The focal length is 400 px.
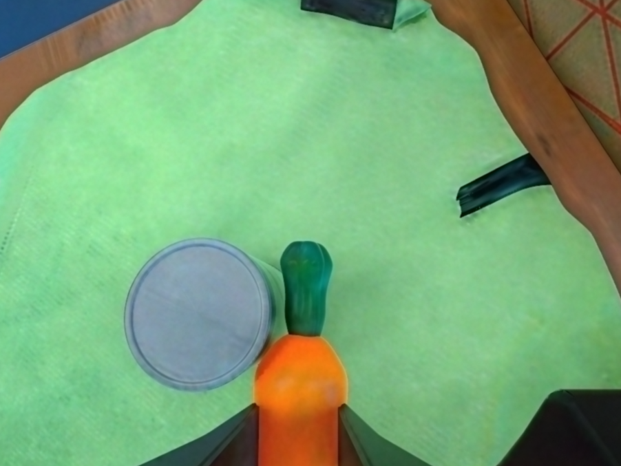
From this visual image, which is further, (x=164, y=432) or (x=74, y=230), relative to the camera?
(x=74, y=230)

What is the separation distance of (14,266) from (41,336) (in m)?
0.037

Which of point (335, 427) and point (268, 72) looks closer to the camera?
point (335, 427)

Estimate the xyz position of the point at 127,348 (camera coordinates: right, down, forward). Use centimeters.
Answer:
(-8.2, 5.1, 17.9)

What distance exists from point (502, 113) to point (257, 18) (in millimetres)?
130

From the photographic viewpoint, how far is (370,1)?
189mm

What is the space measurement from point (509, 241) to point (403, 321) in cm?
5.7

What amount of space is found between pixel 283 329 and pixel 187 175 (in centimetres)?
9.3

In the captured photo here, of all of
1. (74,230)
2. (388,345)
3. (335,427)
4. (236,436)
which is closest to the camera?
(236,436)

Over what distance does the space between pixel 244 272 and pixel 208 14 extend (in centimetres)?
15.7

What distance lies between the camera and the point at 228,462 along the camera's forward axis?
8.1 centimetres

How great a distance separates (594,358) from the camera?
156mm

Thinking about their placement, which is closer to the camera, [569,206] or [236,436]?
[236,436]

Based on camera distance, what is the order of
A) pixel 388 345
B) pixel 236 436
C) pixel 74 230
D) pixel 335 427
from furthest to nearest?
pixel 74 230
pixel 388 345
pixel 335 427
pixel 236 436

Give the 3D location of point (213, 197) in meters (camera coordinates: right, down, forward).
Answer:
(-0.045, -0.017, 0.188)

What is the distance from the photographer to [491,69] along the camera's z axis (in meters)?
0.186

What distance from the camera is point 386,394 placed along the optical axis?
0.164m

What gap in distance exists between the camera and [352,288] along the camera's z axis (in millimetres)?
173

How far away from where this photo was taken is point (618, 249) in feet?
0.542

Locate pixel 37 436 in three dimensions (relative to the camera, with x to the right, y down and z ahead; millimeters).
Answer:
(-119, 89, 177)

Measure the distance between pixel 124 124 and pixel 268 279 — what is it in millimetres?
130

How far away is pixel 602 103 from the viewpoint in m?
0.171

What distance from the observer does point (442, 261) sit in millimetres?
171
